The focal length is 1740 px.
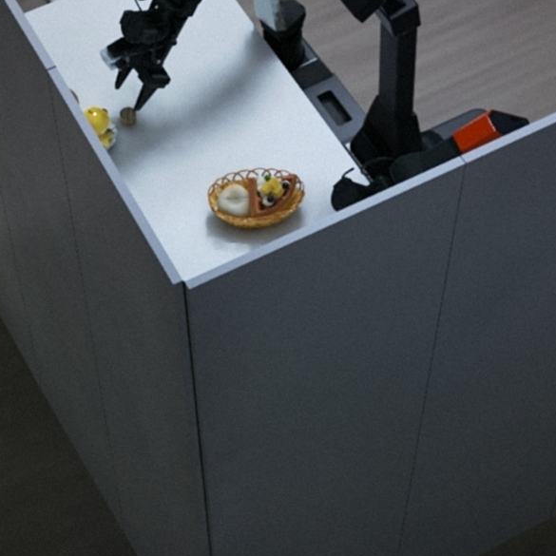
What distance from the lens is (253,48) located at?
136.78 inches

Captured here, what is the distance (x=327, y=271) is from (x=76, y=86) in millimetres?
1181

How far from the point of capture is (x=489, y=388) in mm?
3006

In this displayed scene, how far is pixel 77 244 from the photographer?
280.5cm

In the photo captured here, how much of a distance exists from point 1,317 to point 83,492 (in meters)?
0.496

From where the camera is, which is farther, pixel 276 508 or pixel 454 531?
pixel 454 531

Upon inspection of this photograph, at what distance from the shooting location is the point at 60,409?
3754 mm

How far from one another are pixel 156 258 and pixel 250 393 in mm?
354

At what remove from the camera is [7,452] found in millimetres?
3803

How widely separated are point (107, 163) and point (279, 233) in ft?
2.917

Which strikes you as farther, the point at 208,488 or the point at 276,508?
the point at 276,508

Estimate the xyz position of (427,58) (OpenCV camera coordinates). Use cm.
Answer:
(38.0, -55.9, 443.3)

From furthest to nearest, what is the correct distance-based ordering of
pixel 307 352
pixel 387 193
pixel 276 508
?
pixel 276 508
pixel 307 352
pixel 387 193

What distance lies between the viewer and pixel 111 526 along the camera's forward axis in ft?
12.152

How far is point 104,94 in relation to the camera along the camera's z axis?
340.9cm

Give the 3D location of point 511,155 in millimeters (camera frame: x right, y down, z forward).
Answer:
(325, -170, 2416)

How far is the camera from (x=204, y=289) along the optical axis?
2.273m
